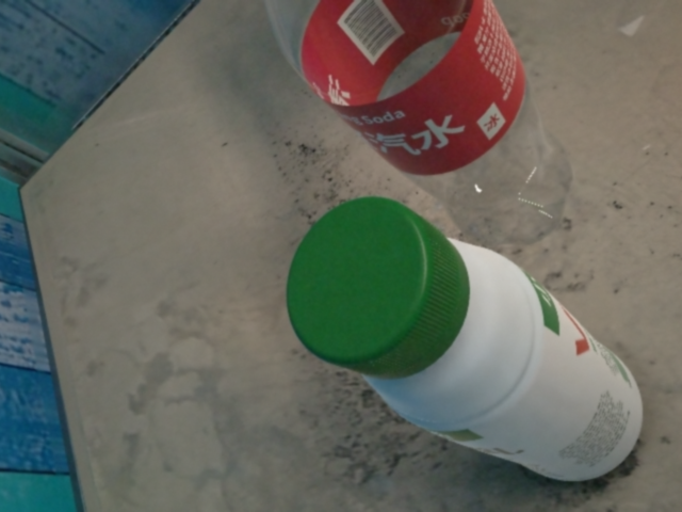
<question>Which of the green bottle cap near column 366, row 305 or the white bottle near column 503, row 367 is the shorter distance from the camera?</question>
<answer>the green bottle cap</answer>
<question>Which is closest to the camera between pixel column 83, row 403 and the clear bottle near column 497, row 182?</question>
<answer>the clear bottle near column 497, row 182</answer>
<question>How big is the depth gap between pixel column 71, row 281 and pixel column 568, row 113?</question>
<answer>197 mm</answer>
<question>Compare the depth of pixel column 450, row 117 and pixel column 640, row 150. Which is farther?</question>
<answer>pixel column 640, row 150</answer>
